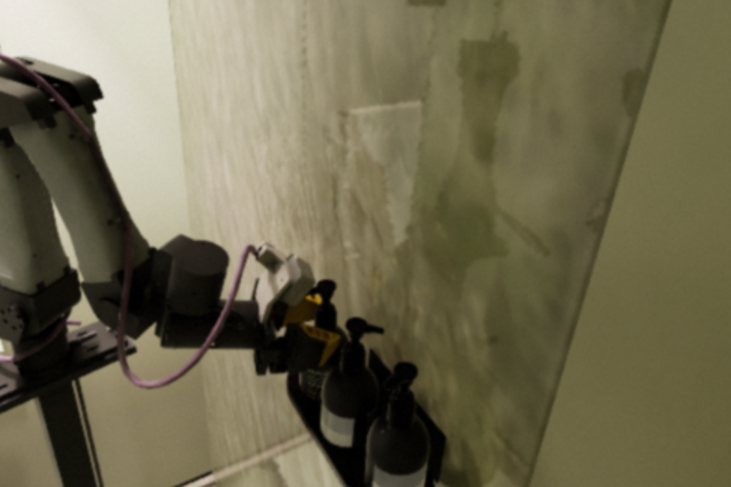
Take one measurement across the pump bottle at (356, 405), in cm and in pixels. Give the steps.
Real size ≈ 6.4 cm
Edges: (321, 404), (377, 407)
Apparent size = sqrt((377 - 321)^2 + (407 - 404)^2) = 56 px
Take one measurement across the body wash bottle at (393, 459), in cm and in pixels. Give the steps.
Real size ≈ 6.3 cm
Edges: (367, 458), (427, 462)
Apparent size = sqrt((427 - 367)^2 + (462 - 458)^2) = 60 px
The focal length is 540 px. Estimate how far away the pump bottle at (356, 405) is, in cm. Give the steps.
Distance from the camera = focal length * real size / apparent size = 540 * 6.4 / 56 = 61.7 cm
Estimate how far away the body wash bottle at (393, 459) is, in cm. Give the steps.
Distance from the camera = focal length * real size / apparent size = 540 * 6.3 / 60 = 56.7 cm
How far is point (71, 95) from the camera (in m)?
0.55
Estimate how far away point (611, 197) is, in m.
0.36
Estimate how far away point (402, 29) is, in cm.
52.0
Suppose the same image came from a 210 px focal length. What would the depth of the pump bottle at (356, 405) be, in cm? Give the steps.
Distance from the camera = focal length * real size / apparent size = 210 * 6.4 / 56 = 24.0 cm
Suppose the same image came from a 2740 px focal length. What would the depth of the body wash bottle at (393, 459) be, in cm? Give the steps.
Distance from the camera = focal length * real size / apparent size = 2740 * 6.3 / 60 = 287.7 cm
